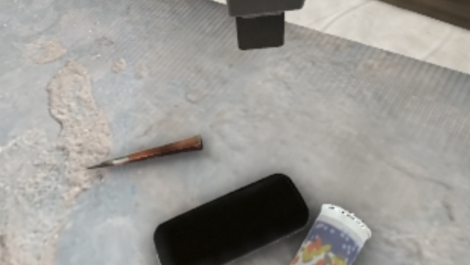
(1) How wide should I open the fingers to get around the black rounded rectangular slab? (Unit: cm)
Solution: 4.5
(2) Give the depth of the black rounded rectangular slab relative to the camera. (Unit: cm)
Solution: 29.5
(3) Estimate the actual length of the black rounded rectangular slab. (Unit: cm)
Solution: 11.3
